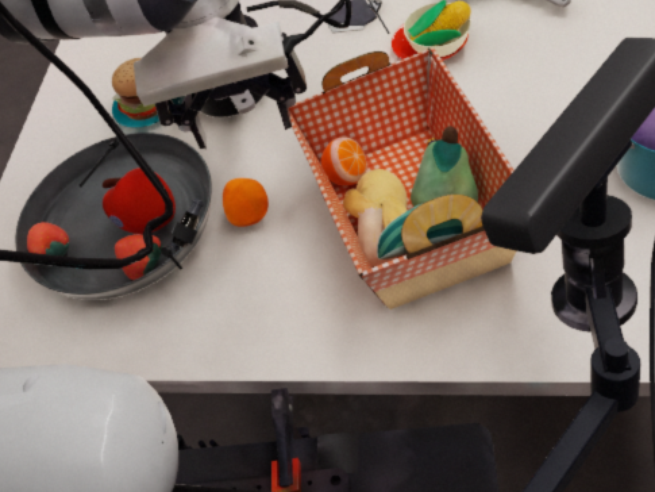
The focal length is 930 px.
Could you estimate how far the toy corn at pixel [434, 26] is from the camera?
It's about 115.0 centimetres away.
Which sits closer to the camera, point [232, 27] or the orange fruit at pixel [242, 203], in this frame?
Point [232, 27] is nearer.
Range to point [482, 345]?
91.5 centimetres or so.
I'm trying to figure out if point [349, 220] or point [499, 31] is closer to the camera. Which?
The closer one is point [349, 220].
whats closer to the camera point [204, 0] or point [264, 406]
Pretty sure it's point [204, 0].
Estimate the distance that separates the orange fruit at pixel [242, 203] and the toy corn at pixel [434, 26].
Approximately 33.2 centimetres.
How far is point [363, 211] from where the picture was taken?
About 97.8 centimetres from the camera.
